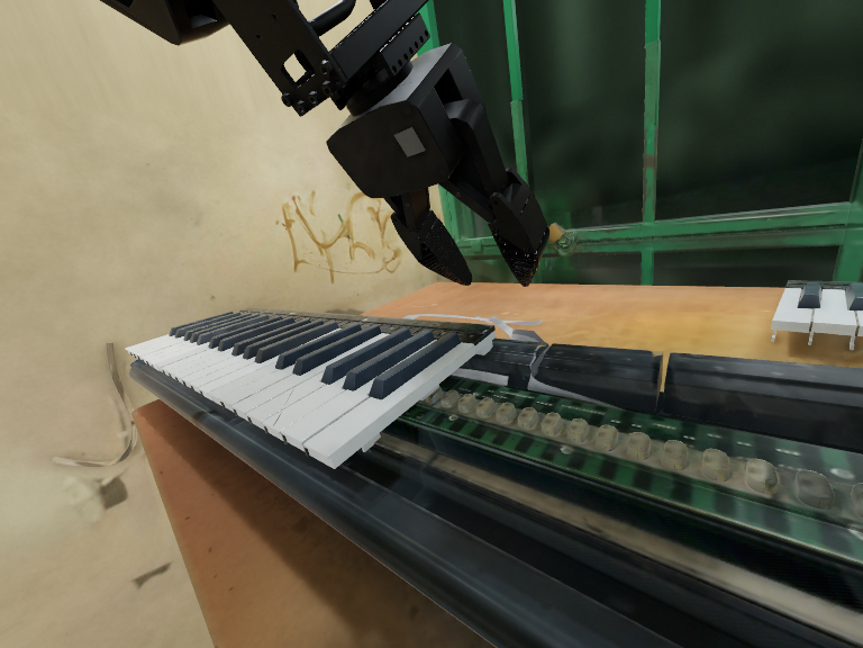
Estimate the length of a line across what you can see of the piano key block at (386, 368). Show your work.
Actual span ≈ 18.1 cm
Edges: (266, 433), (471, 323)
Span in the image = √((471 − 266)² + (433 − 323)²) = 233 px
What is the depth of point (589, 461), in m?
0.159
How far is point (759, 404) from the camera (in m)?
0.175
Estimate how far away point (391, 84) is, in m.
0.171
